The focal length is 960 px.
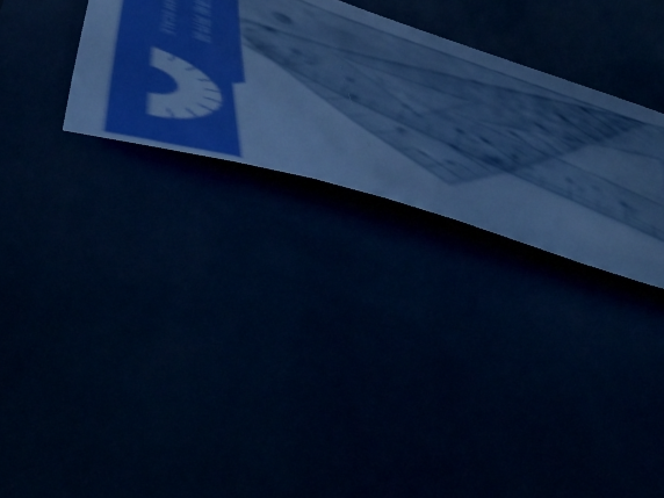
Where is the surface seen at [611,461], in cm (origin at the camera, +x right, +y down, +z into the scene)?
(3.2, 2.4, 10.8)

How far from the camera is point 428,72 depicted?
17.9 centimetres

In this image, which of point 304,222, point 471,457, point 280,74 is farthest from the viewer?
point 280,74

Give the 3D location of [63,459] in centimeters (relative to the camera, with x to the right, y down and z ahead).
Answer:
(-2.2, 1.7, 7.6)

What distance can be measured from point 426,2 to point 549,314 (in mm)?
116

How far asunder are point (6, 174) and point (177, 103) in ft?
0.101

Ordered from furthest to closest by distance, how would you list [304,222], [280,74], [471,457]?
[280,74] → [304,222] → [471,457]

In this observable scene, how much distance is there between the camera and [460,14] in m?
0.231

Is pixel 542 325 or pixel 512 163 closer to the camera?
pixel 542 325

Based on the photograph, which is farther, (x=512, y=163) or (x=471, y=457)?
(x=512, y=163)

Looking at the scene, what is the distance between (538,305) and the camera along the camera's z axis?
0.131 meters

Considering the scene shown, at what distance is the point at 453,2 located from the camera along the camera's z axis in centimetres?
23.6

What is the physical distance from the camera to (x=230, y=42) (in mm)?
154

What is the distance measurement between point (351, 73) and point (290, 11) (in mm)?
19

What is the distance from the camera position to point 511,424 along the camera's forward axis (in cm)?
10.6

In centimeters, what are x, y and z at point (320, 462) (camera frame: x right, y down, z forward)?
(-0.1, 2.0, 8.8)

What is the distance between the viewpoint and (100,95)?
0.410 ft

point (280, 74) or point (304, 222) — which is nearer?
point (304, 222)

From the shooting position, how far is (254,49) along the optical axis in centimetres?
15.6

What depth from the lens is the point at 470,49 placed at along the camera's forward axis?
0.198 metres

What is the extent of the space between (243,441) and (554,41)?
18.7 centimetres

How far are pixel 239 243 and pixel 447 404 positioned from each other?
31 millimetres

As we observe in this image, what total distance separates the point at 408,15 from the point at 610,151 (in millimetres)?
57
